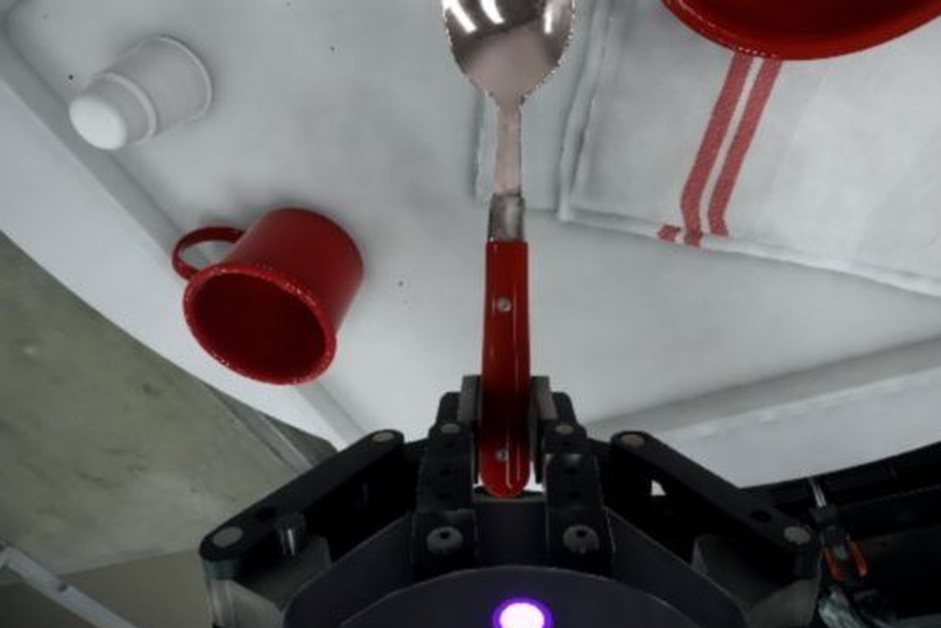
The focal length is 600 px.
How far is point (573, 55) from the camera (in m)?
0.31
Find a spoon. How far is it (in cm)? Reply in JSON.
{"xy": [539, 38], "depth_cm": 19.2}
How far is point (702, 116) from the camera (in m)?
0.31
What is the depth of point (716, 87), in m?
0.30
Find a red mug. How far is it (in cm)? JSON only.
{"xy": [305, 298], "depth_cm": 33.4}
